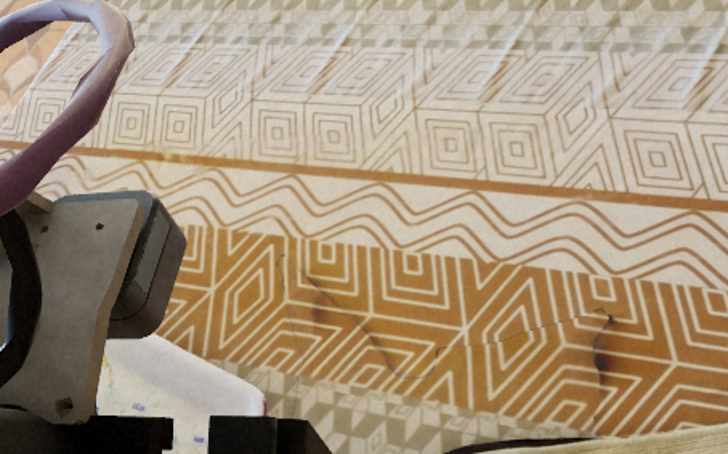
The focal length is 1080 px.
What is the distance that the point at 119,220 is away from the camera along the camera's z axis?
316 mm

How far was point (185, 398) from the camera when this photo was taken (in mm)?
734

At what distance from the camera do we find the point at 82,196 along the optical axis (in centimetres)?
34.0

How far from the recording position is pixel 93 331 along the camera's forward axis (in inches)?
11.66
